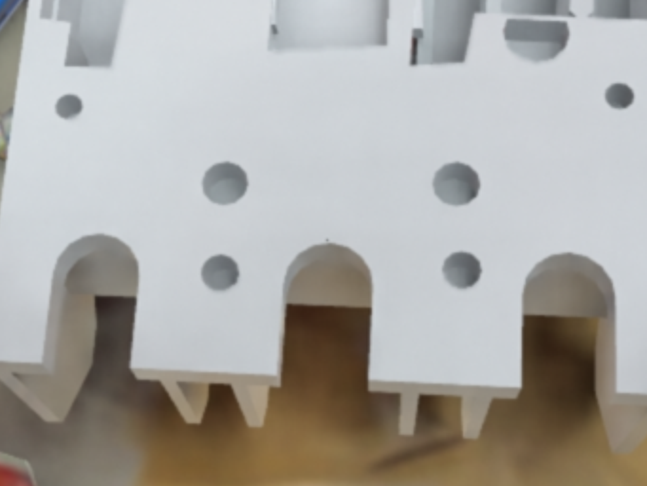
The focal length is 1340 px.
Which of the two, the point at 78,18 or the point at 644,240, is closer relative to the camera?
the point at 644,240

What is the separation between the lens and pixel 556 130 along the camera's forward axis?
14.9 cm

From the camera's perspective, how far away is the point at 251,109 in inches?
5.95

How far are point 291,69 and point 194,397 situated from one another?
0.134ft

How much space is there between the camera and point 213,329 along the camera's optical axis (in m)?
0.142

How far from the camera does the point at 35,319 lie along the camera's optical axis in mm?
143

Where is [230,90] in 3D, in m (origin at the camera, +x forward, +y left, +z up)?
(0.152, 0.011, 0.017)

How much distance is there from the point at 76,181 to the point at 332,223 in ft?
0.095

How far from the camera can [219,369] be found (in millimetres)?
141

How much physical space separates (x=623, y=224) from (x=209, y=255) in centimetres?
4.4

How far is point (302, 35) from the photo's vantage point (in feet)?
0.523

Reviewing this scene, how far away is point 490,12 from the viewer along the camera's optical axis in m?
0.159

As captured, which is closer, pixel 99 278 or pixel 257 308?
pixel 257 308

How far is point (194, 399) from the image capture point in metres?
0.161

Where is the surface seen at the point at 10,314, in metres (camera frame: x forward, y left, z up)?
(0.144, 0.034, -0.008)

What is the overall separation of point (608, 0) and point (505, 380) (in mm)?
58

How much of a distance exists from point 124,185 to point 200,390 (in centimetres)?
3.1

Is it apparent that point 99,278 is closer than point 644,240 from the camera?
No

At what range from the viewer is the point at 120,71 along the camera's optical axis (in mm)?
153

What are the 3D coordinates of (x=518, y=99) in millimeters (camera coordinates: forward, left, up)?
(150, -21, 16)
